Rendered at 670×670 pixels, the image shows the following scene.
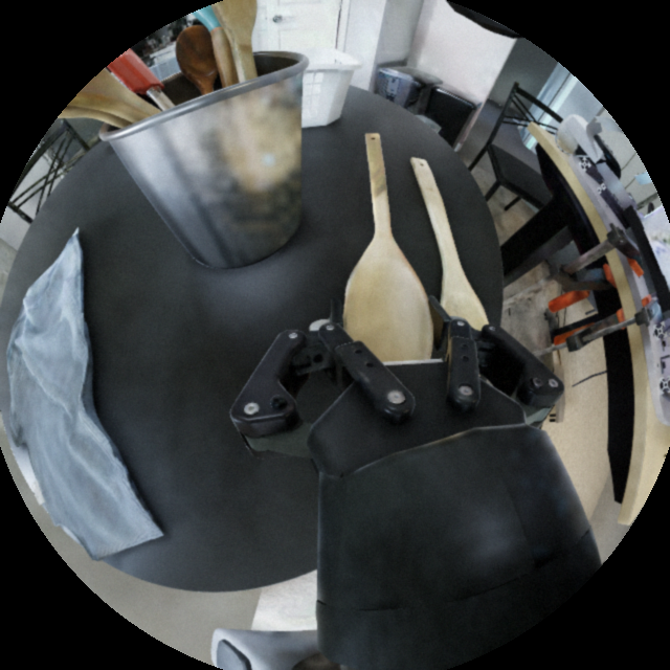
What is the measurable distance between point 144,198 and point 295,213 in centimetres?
25.1

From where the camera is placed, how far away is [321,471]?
0.065 meters

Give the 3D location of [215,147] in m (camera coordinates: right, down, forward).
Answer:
(-0.061, -0.096, 0.088)

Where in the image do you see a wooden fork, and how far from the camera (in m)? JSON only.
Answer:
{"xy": [465, 306], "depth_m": 0.211}

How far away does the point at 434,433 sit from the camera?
6.8 centimetres

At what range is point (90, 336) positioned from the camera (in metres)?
0.179

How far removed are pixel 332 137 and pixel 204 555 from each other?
533mm

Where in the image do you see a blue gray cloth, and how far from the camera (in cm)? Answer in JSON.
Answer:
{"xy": [65, 347], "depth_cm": 15.9}

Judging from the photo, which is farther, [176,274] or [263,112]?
[176,274]

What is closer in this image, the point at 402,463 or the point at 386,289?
the point at 402,463

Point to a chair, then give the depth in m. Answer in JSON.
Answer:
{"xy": [509, 177], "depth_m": 0.761}

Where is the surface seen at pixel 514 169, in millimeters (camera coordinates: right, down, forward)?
(924, -854, 799)

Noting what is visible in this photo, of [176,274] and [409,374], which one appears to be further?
[176,274]

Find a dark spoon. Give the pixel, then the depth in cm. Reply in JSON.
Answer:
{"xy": [208, 90], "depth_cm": 10.2}

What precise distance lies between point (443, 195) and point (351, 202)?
131 millimetres

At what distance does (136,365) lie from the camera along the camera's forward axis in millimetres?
179

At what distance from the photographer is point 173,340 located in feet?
0.619

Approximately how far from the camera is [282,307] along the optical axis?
204mm

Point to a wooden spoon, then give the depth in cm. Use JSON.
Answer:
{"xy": [392, 297], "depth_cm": 16.0}

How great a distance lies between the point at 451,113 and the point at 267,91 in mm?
1810

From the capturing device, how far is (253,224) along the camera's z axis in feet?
0.532

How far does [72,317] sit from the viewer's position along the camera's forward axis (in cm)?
16.5

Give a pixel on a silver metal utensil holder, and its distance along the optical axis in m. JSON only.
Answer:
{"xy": [251, 202], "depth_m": 0.141}
